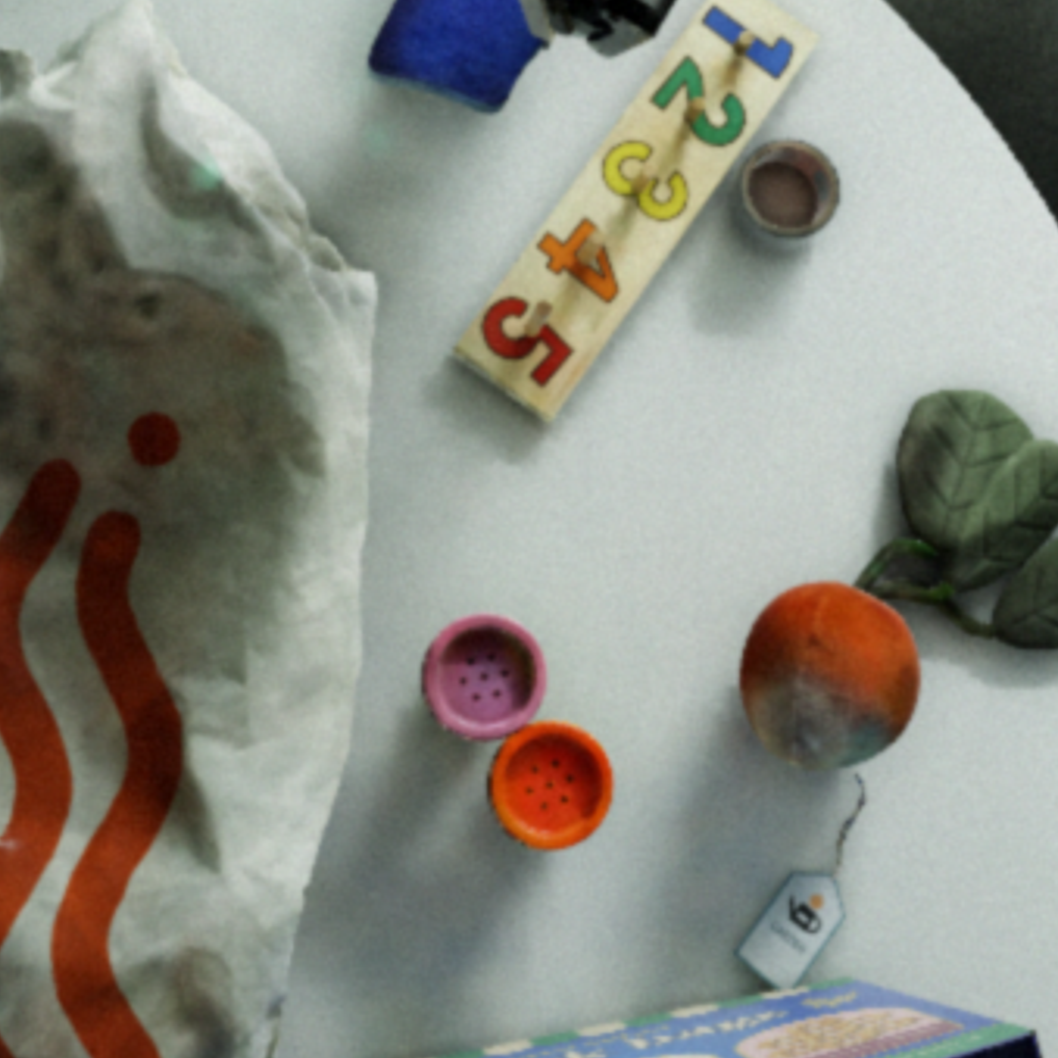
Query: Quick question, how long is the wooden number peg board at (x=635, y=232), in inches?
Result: 8.6 inches
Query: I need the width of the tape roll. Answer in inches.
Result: 2.0 inches
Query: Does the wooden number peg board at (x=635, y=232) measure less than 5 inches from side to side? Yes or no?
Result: yes
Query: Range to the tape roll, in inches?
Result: 38.8 inches
